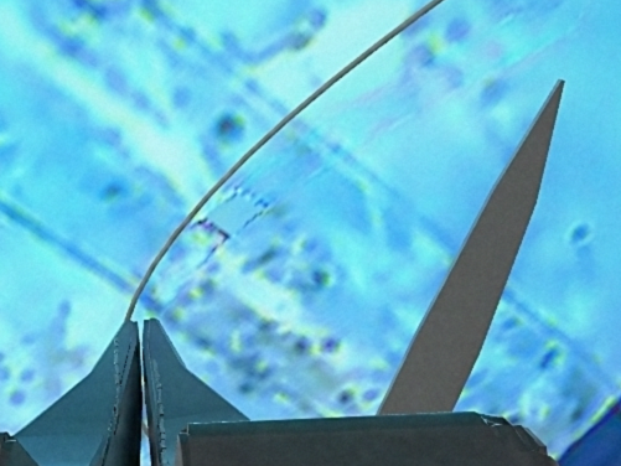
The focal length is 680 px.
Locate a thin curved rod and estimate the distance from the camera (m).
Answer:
[334, 79], 0.142 m

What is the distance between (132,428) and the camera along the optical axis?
0.11 meters

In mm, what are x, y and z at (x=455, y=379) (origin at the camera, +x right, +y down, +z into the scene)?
(32, 34, 160)

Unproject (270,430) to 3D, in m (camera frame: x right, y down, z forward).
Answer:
(-0.002, 0.011, 0.035)

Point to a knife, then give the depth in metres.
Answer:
(429, 378), 0.158 metres

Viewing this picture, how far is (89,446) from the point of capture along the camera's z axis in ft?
0.24

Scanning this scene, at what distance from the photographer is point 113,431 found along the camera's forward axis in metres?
0.08

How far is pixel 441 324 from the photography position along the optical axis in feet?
0.51

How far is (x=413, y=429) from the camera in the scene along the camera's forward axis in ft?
0.12

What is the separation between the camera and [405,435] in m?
0.04

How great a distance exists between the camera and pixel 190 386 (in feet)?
0.32

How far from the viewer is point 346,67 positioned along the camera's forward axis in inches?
5.58
